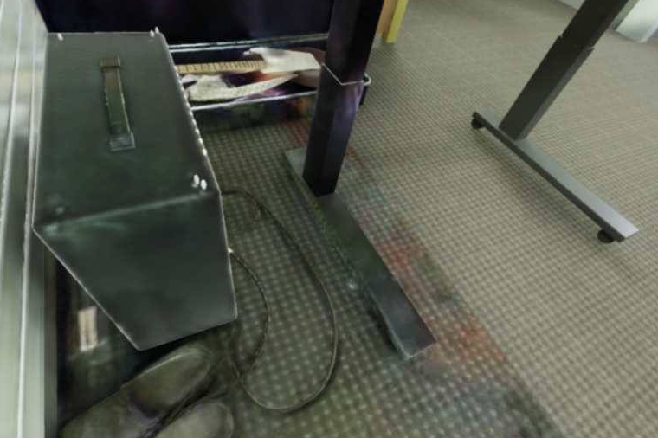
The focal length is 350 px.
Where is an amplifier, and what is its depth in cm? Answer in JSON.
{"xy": [161, 225], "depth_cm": 45.9}
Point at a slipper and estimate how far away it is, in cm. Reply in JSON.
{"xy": [178, 372], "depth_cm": 65.9}
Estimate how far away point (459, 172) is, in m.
1.239
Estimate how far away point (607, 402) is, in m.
0.791
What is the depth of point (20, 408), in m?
0.431
